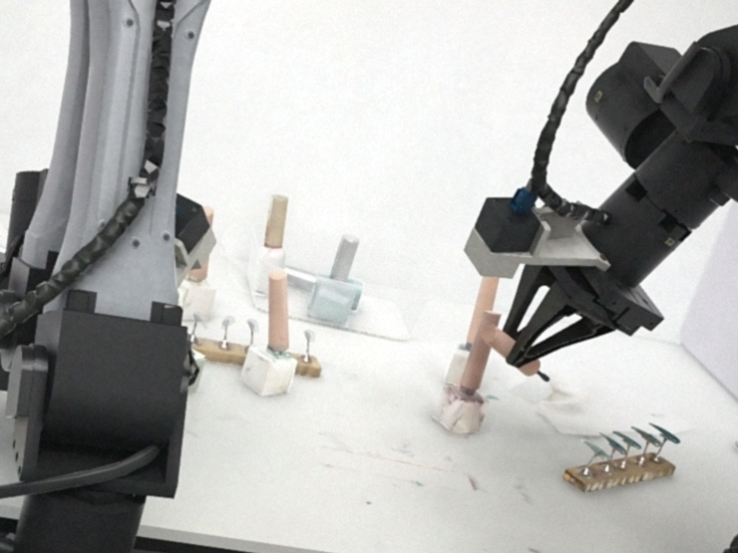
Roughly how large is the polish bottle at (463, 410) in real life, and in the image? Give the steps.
Actual size ≈ 3.7 cm
Opposite edges: (436, 402), (483, 417)
Size in pixels = √((483 - 436)² + (417 - 402)²) = 49 px
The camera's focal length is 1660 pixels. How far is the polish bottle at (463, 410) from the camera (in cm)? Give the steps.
Depth = focal length × actual size / size in pixels = 1660 × 3.7 / 49 = 125.3 cm
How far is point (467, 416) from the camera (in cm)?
125.4
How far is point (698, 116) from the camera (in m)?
1.05
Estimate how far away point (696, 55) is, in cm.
104.7
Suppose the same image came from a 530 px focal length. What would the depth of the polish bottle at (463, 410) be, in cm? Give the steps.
Depth = focal length × actual size / size in pixels = 530 × 3.7 / 49 = 40.0 cm
